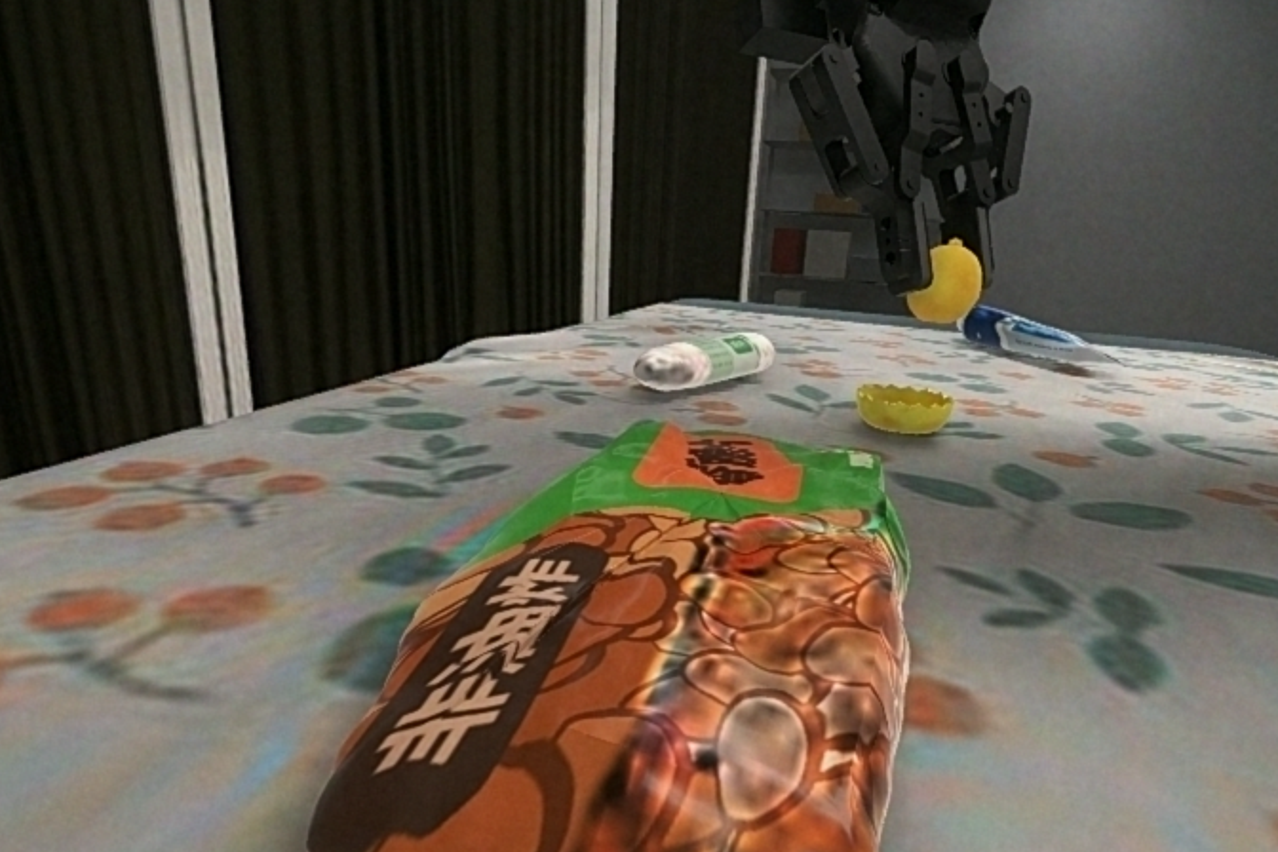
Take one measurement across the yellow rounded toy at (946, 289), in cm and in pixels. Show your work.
True size ≈ 3.5 cm
Endpoints: (931, 321), (966, 249)
Apparent size = √((966 − 931)² + (321 − 249)²) = 80 px
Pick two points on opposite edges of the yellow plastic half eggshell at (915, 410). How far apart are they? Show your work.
True size ≈ 4.4 cm
Endpoints: (857, 405), (950, 414)
Apparent size = √((950 − 857)² + (414 − 405)²) = 93 px
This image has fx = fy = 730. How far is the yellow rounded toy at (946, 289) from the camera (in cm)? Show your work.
Distance = focal length × true size / apparent size = 730 × 3.5 / 80 = 31.9 cm
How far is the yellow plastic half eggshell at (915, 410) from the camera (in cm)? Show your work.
Distance = focal length × true size / apparent size = 730 × 4.4 / 93 = 34.5 cm
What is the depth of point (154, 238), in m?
0.630
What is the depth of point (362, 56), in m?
0.760
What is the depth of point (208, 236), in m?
0.671
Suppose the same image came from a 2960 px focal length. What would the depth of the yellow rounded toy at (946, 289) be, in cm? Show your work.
Distance = focal length × true size / apparent size = 2960 × 3.5 / 80 = 129.5 cm
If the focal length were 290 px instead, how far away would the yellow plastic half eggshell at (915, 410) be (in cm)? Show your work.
Distance = focal length × true size / apparent size = 290 × 4.4 / 93 = 13.7 cm
